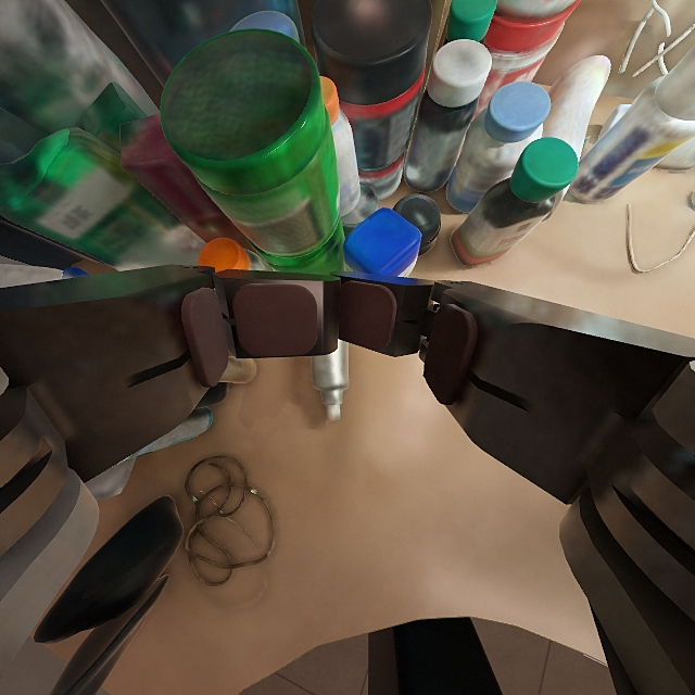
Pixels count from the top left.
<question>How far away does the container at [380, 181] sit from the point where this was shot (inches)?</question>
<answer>Approx. 10.5 in.</answer>
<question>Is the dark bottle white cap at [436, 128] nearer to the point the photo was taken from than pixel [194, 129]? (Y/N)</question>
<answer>N.</answer>
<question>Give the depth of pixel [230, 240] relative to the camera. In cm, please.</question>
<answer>Approx. 19.1 cm.</answer>
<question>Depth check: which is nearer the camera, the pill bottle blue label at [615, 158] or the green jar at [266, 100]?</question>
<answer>The green jar.</answer>
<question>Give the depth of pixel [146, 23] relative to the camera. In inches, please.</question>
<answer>Approx. 7.9 in.</answer>
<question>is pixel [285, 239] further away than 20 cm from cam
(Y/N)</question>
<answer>N.</answer>
